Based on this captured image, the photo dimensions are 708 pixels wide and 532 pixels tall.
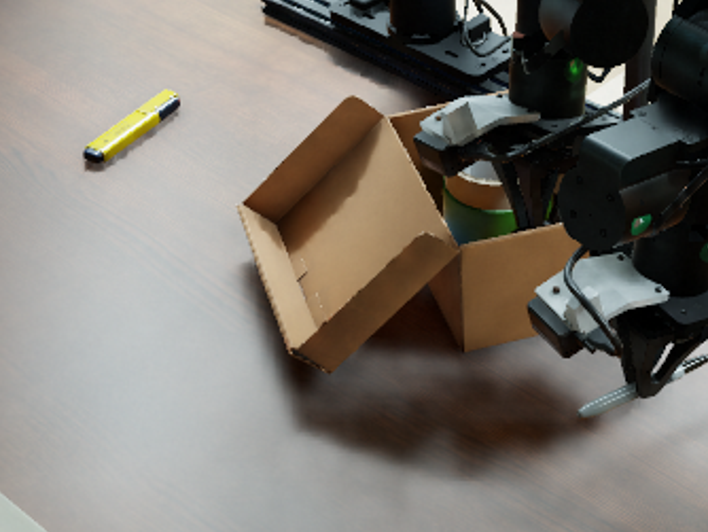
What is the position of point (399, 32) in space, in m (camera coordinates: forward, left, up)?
(1.521, -0.043, 0.219)

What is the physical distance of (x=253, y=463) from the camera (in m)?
1.15

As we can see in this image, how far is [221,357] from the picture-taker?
124.5 cm

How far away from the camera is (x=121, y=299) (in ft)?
4.29

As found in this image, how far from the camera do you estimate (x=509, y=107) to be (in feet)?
3.85

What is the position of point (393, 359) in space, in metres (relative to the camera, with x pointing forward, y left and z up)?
(1.230, -0.030, -0.071)

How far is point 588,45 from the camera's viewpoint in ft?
3.54

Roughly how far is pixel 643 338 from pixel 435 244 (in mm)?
170

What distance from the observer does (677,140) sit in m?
0.98

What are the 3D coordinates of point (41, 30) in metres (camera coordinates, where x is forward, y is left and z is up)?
(1.668, 0.320, 0.241)

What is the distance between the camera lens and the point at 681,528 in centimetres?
107.6

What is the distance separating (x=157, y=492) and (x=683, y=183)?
1.388 feet

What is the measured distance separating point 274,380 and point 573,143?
28.5 centimetres

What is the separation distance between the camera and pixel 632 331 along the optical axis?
108.2 cm

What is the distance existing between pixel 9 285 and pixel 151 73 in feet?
1.10

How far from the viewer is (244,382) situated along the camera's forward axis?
1.22 meters
